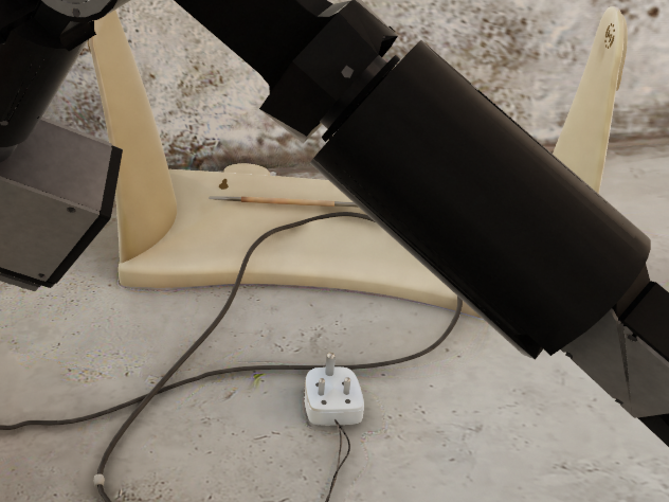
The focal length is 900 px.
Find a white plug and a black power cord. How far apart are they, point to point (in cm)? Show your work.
White plug: at (344, 393), depth ≈ 70.5 cm
Black power cord: at (144, 399), depth ≈ 72.2 cm
Difference in the image plane ≈ 15.9 cm
Depth difference = 72.2 − 70.5 = 1.7 cm
Straight-line distance = √(difference in the image plane² + depth difference²) = √(15.9² + 1.7²) = 16.0 cm
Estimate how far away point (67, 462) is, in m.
0.688
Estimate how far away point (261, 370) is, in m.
0.757
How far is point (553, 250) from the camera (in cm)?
30.4
